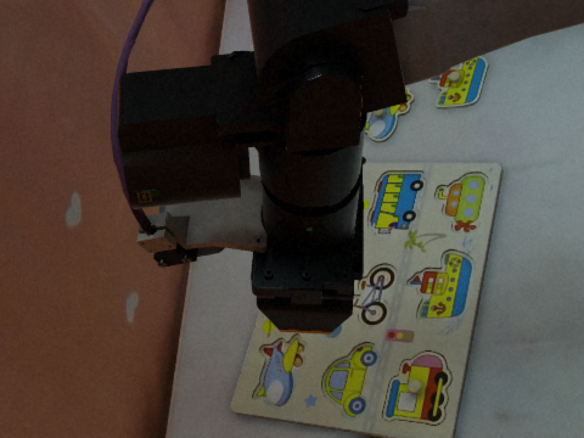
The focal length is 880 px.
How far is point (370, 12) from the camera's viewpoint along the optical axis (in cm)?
36.9

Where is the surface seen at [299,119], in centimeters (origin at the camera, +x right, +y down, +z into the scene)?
(0.4, -4.4, 39.2)

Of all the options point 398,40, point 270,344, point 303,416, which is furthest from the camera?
point 270,344

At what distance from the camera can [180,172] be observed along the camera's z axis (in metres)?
0.442

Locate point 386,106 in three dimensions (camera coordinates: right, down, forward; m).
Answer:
(0.044, -0.053, 0.412)

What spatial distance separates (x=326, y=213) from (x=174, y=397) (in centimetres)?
47.3

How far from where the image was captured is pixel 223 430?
2.811 feet

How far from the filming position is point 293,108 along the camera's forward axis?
1.265 ft

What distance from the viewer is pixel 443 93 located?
0.982m

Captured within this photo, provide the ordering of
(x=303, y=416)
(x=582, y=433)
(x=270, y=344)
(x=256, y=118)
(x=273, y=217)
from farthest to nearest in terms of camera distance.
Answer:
(x=270, y=344) > (x=303, y=416) > (x=582, y=433) > (x=273, y=217) > (x=256, y=118)

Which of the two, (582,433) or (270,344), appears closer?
(582,433)

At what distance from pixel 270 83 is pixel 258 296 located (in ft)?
0.553

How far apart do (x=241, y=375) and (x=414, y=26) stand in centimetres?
56.1

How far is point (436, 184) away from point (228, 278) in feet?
0.803

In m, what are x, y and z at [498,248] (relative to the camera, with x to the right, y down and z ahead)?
(0.199, 0.029, 0.855)

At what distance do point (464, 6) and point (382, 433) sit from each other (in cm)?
49.8

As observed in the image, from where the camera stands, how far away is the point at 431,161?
941mm

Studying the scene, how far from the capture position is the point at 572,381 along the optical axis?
75.9 centimetres

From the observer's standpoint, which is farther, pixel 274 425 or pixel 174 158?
pixel 274 425

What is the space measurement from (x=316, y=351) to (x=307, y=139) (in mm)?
477

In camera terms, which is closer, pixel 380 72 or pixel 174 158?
pixel 380 72

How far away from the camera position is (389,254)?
88.9 centimetres

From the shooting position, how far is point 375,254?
0.895m
